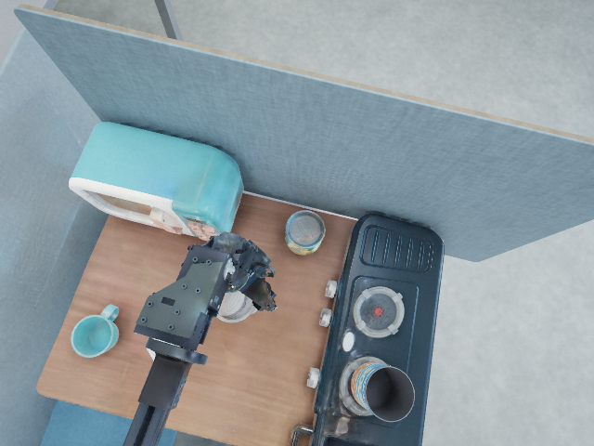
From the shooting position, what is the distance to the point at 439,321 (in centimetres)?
126.4

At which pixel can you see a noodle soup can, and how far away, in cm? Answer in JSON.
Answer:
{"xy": [378, 393], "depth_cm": 52.0}

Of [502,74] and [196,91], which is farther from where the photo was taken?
[502,74]

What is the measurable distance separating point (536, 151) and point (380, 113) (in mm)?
167

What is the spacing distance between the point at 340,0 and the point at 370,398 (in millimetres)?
1725

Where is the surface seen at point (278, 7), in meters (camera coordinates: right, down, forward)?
(-0.082, -0.972, 1.644)

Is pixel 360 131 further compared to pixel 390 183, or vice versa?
pixel 390 183

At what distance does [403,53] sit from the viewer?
160.3 cm

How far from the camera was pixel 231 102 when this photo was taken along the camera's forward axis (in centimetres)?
42.5

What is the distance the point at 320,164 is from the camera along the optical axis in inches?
20.35

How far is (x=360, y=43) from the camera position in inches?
63.30

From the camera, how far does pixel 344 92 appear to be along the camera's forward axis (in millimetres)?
361

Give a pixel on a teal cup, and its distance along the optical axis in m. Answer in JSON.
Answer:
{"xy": [88, 331], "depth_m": 0.564}

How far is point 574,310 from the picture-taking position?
130.0cm

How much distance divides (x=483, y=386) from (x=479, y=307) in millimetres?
258

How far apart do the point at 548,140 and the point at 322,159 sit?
0.841 feet

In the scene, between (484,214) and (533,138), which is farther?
(484,214)

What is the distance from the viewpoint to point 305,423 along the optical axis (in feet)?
1.804

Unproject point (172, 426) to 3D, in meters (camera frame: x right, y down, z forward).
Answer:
(-0.185, 0.301, 0.540)
